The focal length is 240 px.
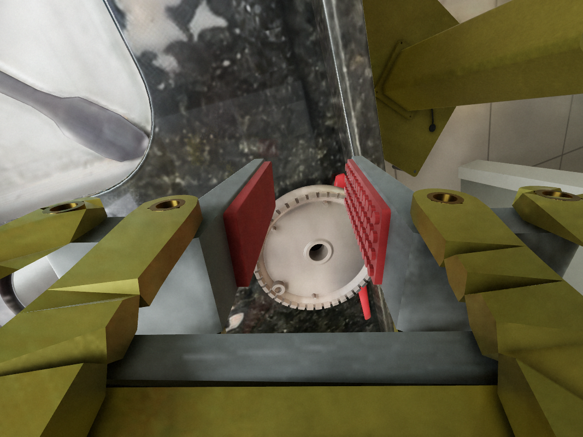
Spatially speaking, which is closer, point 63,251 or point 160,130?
point 63,251

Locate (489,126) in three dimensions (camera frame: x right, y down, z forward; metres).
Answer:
(1.103, -0.511, 1.268)

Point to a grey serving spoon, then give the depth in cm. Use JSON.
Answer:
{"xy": [84, 126], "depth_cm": 25.3}

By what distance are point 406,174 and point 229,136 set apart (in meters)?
1.28

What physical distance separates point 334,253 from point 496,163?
1484 mm

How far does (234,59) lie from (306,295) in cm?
18.9

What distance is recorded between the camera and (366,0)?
704 mm

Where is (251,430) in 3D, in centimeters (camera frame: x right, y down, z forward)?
(-0.3, 1.5, 1.7)

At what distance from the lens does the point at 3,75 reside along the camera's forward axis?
22.8 cm

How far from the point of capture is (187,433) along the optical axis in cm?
1.8

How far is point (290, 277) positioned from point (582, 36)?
0.53m

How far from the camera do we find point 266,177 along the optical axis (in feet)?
0.31

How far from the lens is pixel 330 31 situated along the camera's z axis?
0.15 meters

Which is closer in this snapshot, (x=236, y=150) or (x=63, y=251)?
(x=63, y=251)

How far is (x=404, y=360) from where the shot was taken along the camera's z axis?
0.071 ft

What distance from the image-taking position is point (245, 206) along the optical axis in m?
0.06

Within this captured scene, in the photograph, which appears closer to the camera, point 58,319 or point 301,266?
point 58,319

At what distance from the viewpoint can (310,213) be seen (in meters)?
0.19
